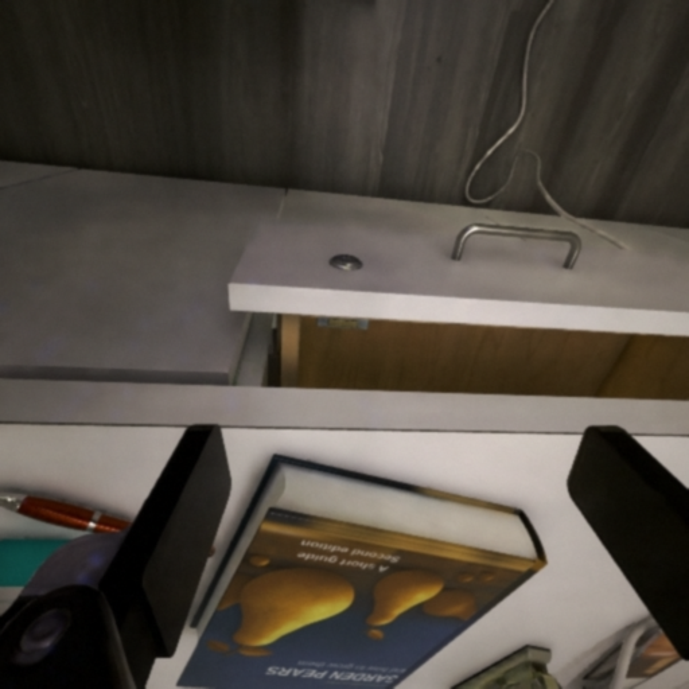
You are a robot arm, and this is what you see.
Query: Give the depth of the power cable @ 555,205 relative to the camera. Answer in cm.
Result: Around 70.0 cm
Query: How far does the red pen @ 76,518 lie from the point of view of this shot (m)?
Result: Around 0.229 m
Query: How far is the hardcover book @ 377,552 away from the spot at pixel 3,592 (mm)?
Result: Around 227 mm
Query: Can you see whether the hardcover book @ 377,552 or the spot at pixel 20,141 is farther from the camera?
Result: The spot at pixel 20,141
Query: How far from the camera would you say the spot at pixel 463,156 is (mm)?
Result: Around 946 mm
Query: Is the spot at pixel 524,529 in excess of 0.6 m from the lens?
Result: No
